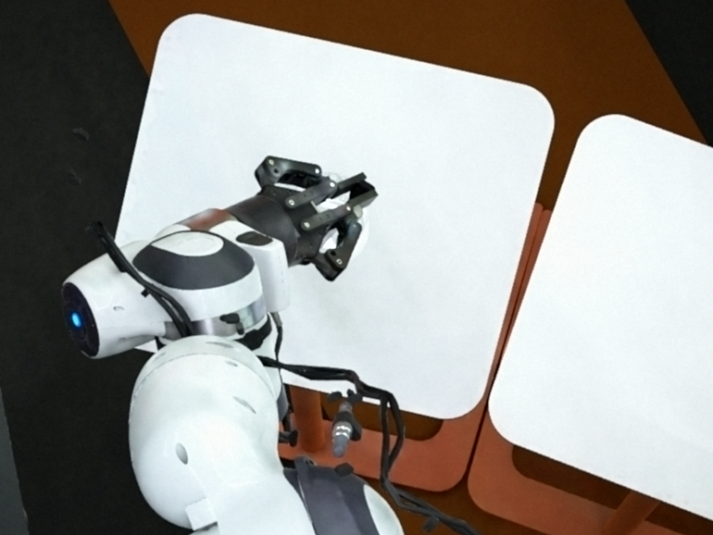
- Which of the two, the point at [481, 10] or the point at [381, 97], is further from the camera?
a: the point at [481, 10] b: the point at [381, 97]
- a
- 500 cm — is the point at [520, 473] closer than that to the camera?
a: No b: Yes
- b
- How far from the camera would you say the point at [165, 122] is?
a: 383 cm b: 225 cm
- b
- How far off is the point at [323, 80] from whoever took this picture?
a: 226 cm b: 130 cm
- a
